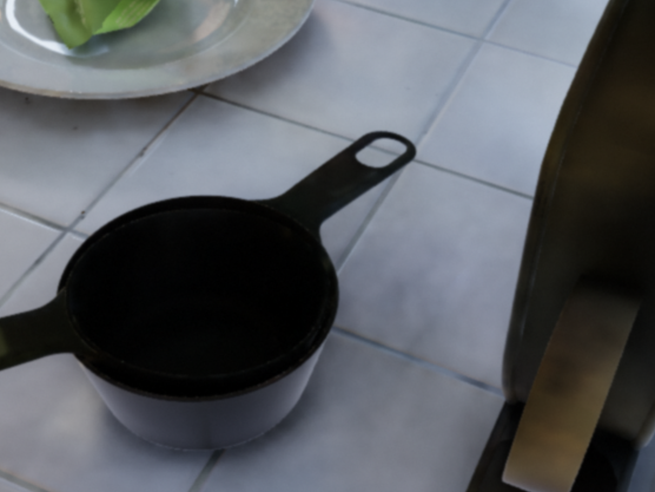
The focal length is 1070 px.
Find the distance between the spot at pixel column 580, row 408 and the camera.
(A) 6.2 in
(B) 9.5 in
(B) 9.5 in
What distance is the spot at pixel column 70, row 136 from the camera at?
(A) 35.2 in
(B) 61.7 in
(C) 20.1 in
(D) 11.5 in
(C) 20.1 in
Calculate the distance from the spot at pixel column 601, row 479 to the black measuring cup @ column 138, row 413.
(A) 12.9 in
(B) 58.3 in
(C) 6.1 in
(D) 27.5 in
(C) 6.1 in
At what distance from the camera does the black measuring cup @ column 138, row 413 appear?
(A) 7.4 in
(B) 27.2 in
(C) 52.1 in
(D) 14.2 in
(D) 14.2 in
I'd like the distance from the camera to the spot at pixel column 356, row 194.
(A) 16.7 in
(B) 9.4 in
(A) 16.7 in
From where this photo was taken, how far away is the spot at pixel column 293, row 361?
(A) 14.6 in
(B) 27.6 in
(A) 14.6 in
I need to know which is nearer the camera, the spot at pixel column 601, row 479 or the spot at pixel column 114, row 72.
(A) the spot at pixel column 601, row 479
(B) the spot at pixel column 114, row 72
(A) the spot at pixel column 601, row 479
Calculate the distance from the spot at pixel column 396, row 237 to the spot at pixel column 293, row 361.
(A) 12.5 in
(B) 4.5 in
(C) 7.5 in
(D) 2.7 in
(B) 4.5 in
